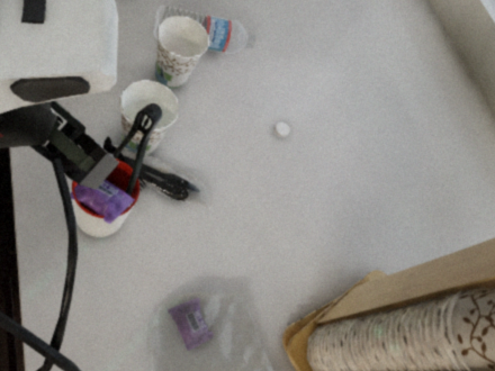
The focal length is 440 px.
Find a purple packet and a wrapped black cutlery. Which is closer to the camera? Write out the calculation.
Purple packet: at (98, 201), depth ≈ 56.8 cm
Wrapped black cutlery: at (160, 181), depth ≈ 70.9 cm
Comparison: 56.8 < 70.9
Answer: purple packet
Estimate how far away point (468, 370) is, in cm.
38.2
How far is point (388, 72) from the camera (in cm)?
98.1
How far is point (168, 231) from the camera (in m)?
0.696
